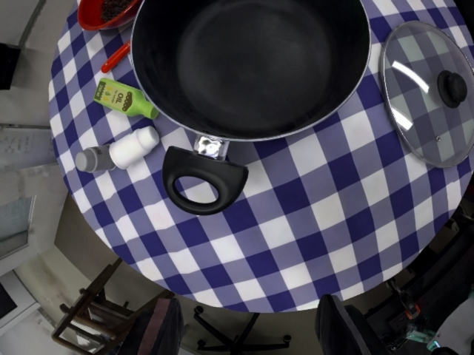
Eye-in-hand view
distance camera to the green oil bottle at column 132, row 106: 0.275 meters
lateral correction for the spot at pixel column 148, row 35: left
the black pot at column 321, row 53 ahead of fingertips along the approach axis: 0.198 meters
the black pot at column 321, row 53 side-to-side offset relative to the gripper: right: 0.110 meters
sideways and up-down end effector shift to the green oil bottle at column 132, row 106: left: 0.156 meters, up: 0.128 meters
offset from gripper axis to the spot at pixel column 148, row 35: left: 0.112 meters, up: 0.207 meters
